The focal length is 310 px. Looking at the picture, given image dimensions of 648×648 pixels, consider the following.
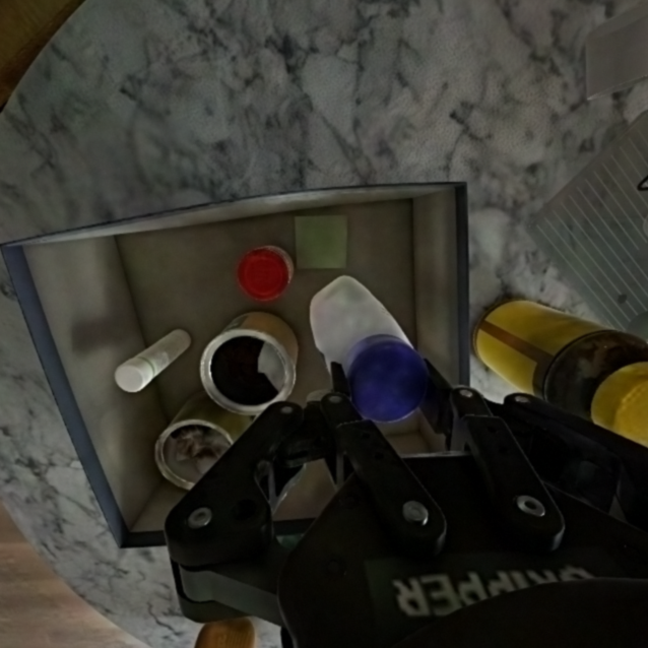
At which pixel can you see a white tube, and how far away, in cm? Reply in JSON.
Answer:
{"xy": [177, 337], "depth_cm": 31.9}

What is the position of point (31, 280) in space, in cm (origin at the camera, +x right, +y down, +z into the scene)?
(-20.6, -3.0, 22.3)

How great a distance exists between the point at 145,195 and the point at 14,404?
0.957 feet

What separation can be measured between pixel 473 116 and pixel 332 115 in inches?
5.14

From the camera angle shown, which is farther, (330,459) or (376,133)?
(376,133)

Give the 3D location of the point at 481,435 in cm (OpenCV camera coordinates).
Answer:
(4.6, 3.2, 9.1)

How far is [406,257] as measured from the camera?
0.32 m

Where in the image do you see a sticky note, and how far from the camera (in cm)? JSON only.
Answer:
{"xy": [316, 240], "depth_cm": 31.4}

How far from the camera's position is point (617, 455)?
0.09 metres

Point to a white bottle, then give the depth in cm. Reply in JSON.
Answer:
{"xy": [336, 319], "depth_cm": 17.1}

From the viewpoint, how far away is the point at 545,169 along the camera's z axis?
0.999 feet

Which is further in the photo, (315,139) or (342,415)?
(315,139)

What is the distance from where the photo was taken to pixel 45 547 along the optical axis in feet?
1.39

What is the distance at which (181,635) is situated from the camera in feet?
1.57

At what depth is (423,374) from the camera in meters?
0.14

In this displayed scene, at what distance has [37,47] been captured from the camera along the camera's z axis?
0.986ft

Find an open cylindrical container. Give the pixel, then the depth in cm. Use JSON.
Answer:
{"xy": [235, 376], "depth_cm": 33.4}

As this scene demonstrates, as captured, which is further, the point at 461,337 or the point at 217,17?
the point at 217,17

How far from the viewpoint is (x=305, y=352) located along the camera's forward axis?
1.149ft

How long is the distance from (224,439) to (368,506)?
0.29 m

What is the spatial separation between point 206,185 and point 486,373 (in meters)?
0.36
